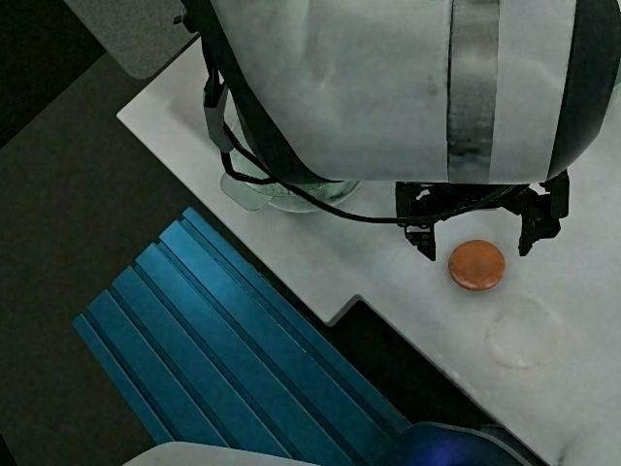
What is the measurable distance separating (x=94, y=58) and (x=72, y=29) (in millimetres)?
201

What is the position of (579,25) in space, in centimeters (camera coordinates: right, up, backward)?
(10.9, 8.3, -21.8)

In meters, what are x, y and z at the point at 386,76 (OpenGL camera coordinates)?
(0.033, 0.068, -0.235)

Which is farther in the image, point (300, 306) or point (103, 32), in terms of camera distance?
point (300, 306)

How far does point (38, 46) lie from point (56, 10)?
0.544 ft

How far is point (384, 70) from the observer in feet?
0.771

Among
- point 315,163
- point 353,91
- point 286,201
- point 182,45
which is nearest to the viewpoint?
point 353,91

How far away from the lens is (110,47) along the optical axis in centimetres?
79.9

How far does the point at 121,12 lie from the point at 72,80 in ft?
3.871

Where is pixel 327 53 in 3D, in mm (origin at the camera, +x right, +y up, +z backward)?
(8, 80, -242)

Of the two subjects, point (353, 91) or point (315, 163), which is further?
point (315, 163)

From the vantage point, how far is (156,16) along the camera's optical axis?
821mm

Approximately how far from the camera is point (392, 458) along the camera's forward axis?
0.481 m

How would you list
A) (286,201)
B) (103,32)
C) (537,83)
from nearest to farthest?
(537,83) < (286,201) < (103,32)

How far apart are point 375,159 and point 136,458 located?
6.46 inches

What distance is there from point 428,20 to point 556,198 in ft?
0.919

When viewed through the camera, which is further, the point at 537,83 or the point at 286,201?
the point at 286,201

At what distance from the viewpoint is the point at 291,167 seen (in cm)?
27.5

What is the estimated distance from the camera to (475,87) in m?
0.226

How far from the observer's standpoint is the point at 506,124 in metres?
0.228

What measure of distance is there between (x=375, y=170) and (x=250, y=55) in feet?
0.295

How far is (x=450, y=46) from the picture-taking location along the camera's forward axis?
0.745 ft

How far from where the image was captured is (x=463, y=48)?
8.89 inches
